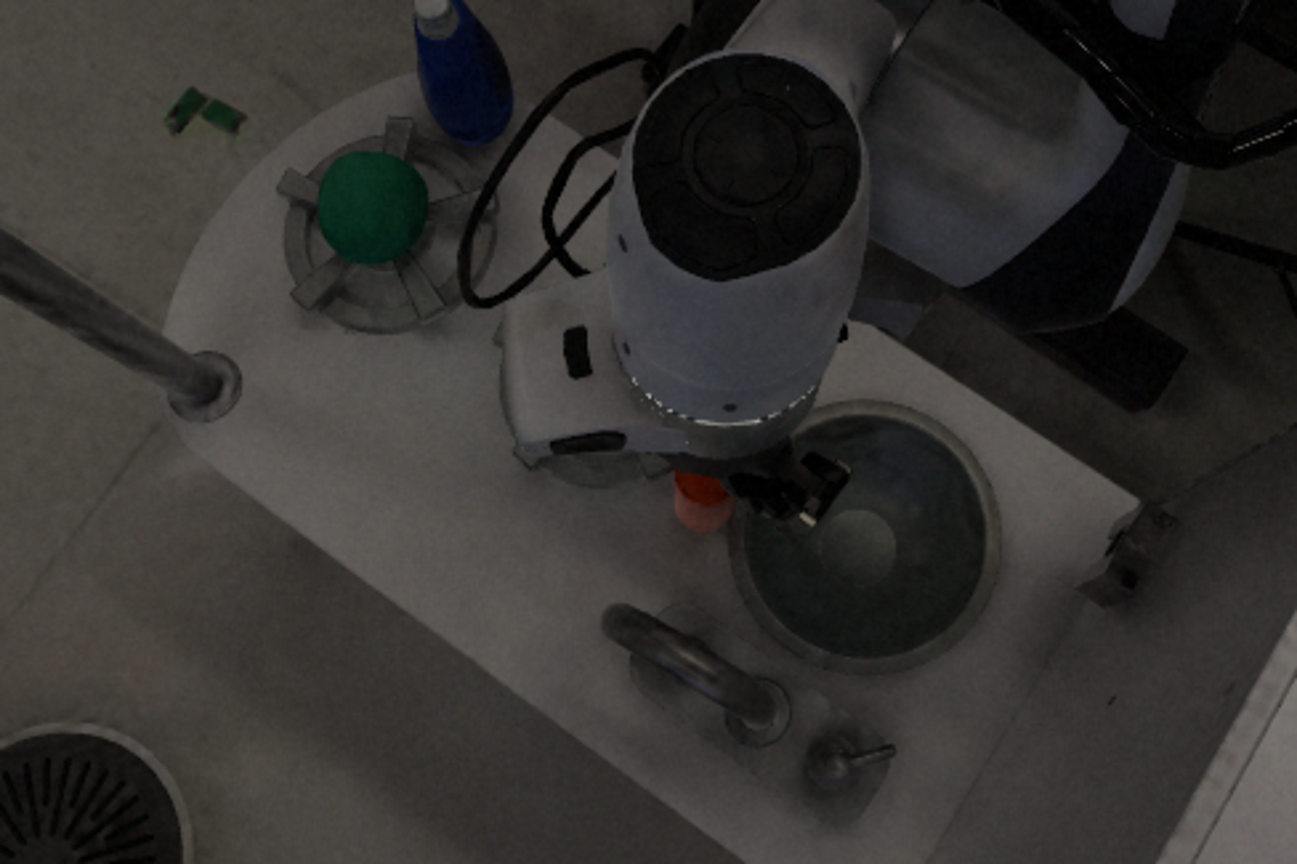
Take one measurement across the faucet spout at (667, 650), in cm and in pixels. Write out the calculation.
Actual span ≈ 9.7 cm
Endpoints: (603, 610), (775, 717)
Span in pixels = √((775 − 603)² + (717 − 610)²) = 203 px
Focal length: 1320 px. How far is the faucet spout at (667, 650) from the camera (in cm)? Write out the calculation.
Distance from the camera = focal length × actual span / span in pixels = 1320 × 9.7 / 203 = 63.1 cm
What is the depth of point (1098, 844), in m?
0.45
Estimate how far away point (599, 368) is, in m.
0.51
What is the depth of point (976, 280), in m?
0.47
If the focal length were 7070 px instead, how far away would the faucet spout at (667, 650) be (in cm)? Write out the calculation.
Distance from the camera = focal length × actual span / span in pixels = 7070 × 9.7 / 203 = 337.8 cm
